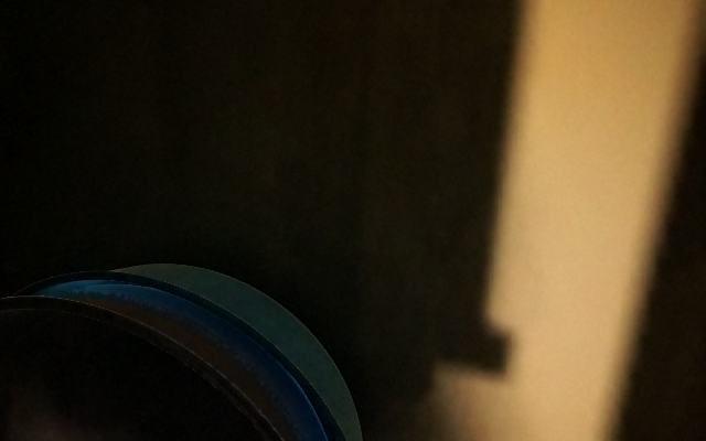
The spot at pixel (x=293, y=130) sits 17.2 cm from the camera.
In camera coordinates, the spot at pixel (x=276, y=158) has a depth of 17.5 cm.
As far as I can tell, the spot at pixel (x=218, y=316) is 15.2 cm from the camera.
As far as I can tell, the spot at pixel (x=201, y=21) is 17.0 cm from the camera.
From the lens, the spot at pixel (x=620, y=294) is about 16.1 cm away.
The spot at pixel (x=239, y=327) lies at roughly 14.4 cm from the camera.
Measured in 3D, the distance from the spot at pixel (x=293, y=130) to the spot at pixel (x=239, y=327) is 5.5 cm.
